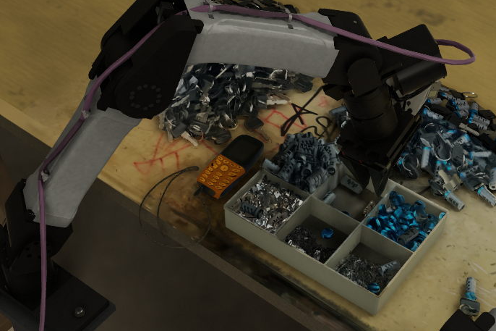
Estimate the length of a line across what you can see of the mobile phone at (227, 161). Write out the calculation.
Physical size ≈ 5.1 cm
Edges: (219, 153), (242, 177)
Apparent size = √((242 - 219)² + (177 - 153)²) = 33 px
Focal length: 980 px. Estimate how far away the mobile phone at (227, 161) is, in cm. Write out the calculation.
Depth = focal length × physical size / apparent size = 980 × 5.1 / 33 = 151.5 cm
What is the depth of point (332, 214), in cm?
134.2
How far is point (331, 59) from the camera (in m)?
1.10
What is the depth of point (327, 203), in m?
1.37
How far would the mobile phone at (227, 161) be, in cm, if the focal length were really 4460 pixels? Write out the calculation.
Depth = focal length × physical size / apparent size = 4460 × 5.1 / 33 = 689.3 cm
